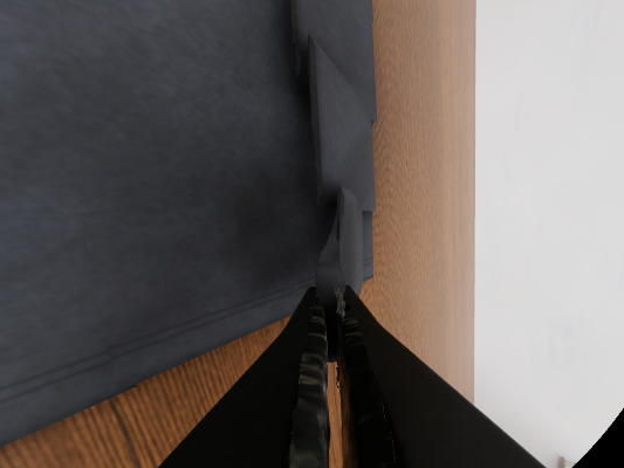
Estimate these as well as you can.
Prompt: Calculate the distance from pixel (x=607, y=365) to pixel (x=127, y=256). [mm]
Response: 607 mm.

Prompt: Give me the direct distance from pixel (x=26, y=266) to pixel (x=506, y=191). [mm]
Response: 509 mm.

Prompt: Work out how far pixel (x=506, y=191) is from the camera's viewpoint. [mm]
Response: 352 mm.

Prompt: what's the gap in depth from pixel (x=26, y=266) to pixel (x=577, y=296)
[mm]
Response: 233 mm.

